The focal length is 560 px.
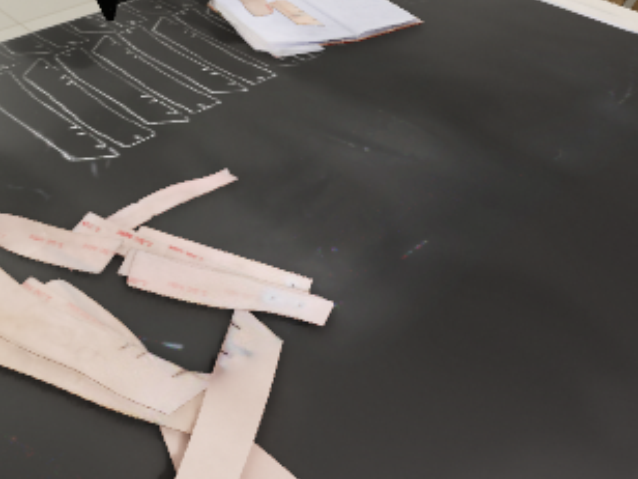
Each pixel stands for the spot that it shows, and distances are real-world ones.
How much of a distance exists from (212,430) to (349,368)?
0.447 ft

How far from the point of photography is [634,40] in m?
1.129

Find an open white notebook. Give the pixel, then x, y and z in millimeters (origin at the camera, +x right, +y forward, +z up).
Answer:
[336,1], at (28, 989, 420)

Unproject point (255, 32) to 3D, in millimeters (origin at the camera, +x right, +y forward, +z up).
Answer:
(-101, 867, 327)

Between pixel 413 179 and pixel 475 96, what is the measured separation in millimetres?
252

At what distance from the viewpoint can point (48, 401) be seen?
0.409 meters

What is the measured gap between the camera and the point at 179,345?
1.539ft

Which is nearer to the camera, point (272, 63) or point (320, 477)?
point (320, 477)

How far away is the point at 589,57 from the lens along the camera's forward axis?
104.1cm

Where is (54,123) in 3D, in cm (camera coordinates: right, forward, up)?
(-32.1, 63.8, 14.1)

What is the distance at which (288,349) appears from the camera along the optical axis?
49.1cm

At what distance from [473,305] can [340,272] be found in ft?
0.430

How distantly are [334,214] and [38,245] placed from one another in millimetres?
310

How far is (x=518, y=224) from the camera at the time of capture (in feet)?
2.214

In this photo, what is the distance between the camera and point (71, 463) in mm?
384

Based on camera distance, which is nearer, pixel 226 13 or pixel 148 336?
pixel 148 336

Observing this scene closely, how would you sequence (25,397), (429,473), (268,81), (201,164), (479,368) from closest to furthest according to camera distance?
(25,397) → (429,473) → (479,368) → (201,164) → (268,81)

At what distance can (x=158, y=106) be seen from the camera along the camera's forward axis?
70.2cm
